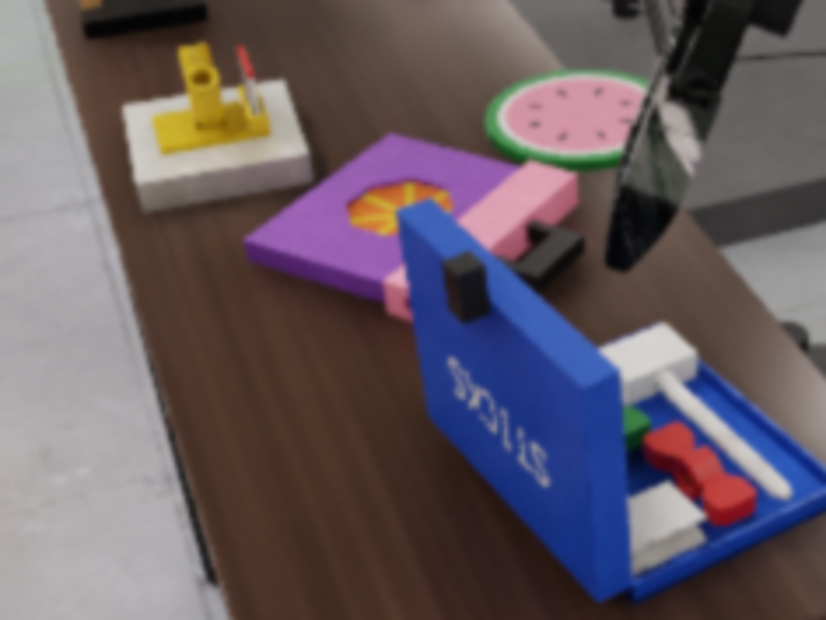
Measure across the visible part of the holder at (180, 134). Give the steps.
Real size ≈ 6.6 cm
Opposite edges: (196, 45), (215, 146)
Size in the image = √((215 - 196)² + (146 - 45)²) = 103 px
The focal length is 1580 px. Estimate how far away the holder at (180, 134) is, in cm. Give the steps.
Depth = focal length · real size / size in the image = 1580 · 6.6 / 103 = 101.2 cm
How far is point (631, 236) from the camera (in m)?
0.70
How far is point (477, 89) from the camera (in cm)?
113.2
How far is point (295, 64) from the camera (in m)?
1.17
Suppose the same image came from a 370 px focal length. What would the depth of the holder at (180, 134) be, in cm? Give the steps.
Depth = focal length · real size / size in the image = 370 · 6.6 / 103 = 23.7 cm
